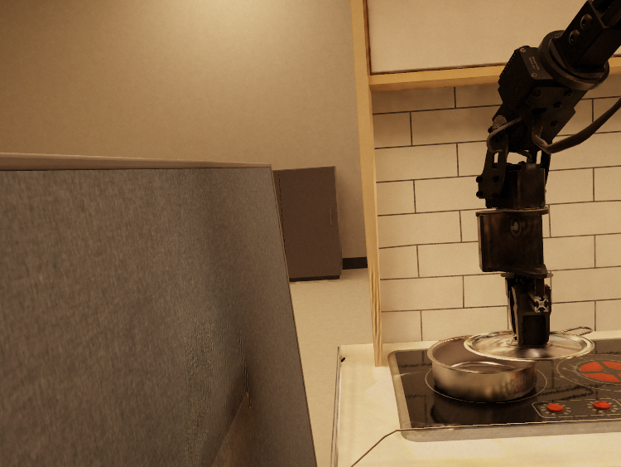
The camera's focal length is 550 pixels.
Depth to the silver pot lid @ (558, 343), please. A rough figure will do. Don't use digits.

forty-three centimetres

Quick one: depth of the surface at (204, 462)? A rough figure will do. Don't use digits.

fifty-five centimetres

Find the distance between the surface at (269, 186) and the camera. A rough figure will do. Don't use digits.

one hundred eighteen centimetres

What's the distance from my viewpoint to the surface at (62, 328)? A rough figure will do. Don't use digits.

thirty-four centimetres

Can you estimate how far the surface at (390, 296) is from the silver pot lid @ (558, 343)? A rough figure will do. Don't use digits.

twenty-three centimetres

